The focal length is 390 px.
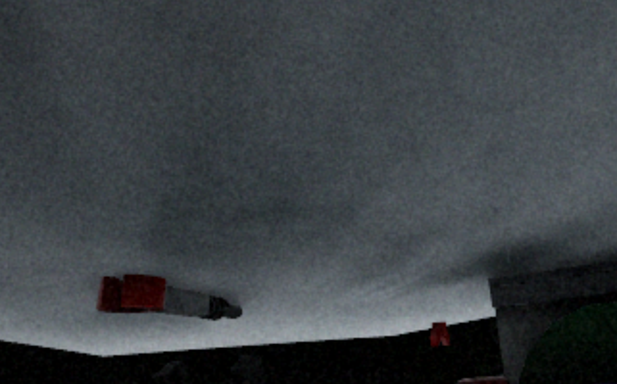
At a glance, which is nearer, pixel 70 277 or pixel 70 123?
pixel 70 123

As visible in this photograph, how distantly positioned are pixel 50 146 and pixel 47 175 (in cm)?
1.3

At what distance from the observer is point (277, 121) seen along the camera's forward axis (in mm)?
67

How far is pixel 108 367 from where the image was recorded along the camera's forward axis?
1.514 meters

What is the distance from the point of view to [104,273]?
165 millimetres

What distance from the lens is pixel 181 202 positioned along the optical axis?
9.9 centimetres

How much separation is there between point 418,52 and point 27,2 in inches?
1.57

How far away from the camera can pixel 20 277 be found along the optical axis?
0.167m

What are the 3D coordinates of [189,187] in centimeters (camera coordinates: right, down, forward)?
(-2.1, 0.0, 9.1)

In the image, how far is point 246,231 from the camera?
11.9 cm

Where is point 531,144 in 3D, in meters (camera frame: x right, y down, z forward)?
(0.044, -0.009, 0.068)

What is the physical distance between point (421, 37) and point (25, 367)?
179.2 centimetres

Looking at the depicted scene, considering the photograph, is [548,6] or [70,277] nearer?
[548,6]

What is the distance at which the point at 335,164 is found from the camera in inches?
3.11

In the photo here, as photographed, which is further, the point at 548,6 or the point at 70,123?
the point at 70,123

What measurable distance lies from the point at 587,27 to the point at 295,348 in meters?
1.744

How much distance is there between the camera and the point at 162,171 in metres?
0.085
